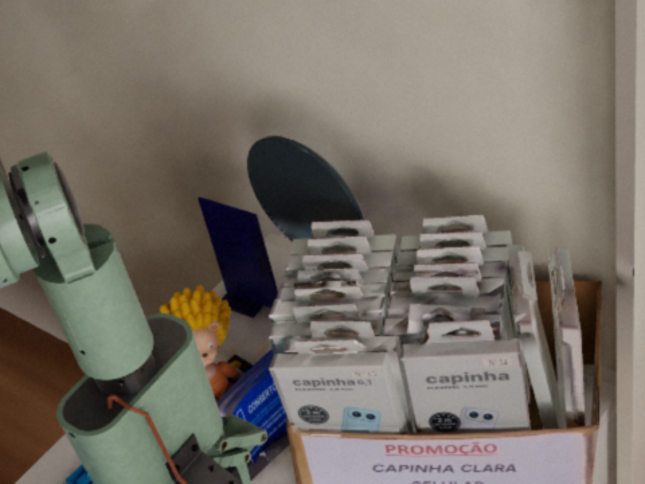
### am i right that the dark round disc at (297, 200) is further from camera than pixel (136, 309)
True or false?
True.

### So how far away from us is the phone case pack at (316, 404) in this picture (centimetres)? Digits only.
93.0

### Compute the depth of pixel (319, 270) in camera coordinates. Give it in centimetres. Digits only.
94.4

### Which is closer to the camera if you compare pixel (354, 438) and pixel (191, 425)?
pixel (191, 425)

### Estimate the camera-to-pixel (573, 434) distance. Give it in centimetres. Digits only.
91.2

